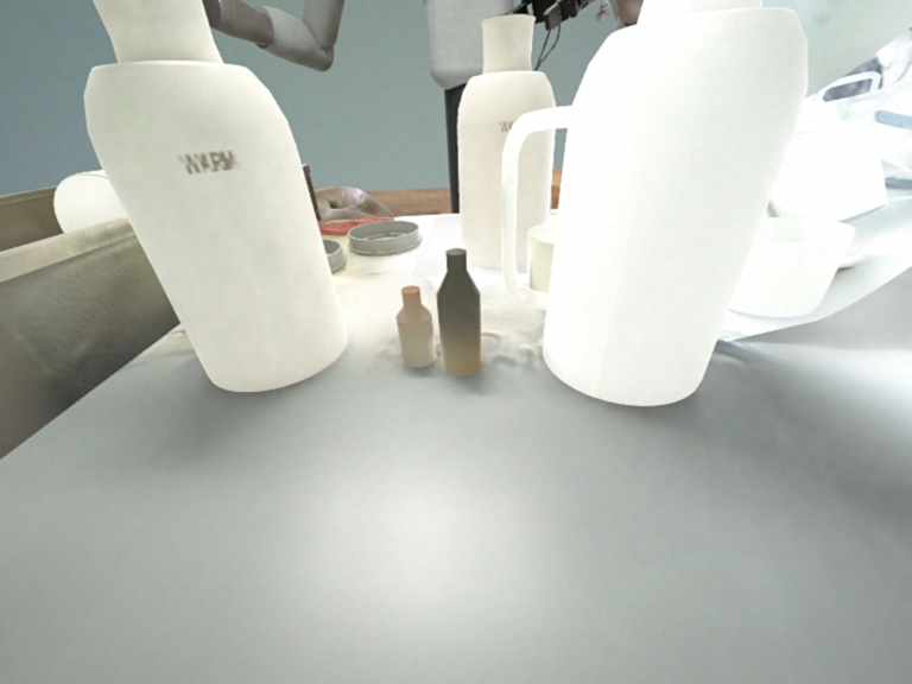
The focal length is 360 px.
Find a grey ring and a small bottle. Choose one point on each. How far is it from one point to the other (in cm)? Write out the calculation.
Grey ring: at (384, 235), depth ~ 66.9 cm
Small bottle: at (418, 314), depth ~ 30.3 cm
Gap across the image ~ 20.3 cm
Depth gap = 66.9 - 30.3 = 36.6 cm
Straight-line distance = sqrt(gap across the image**2 + depth gap**2) = sqrt(20.3**2 + 36.6**2) = 41.9 cm
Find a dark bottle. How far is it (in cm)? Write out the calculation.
Position in the image: (464, 336)
Opposite edges: (457, 248), (459, 376)
Apparent size = sqrt((459 - 457)**2 + (376 - 248)**2) = 128 px
True size ~ 10.8 cm
Distance = focal length * true size / apparent size = 360 * 10.8 / 128 = 30.4 cm
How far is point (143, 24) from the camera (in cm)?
20.8
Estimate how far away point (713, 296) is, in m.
0.225
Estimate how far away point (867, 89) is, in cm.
41.7
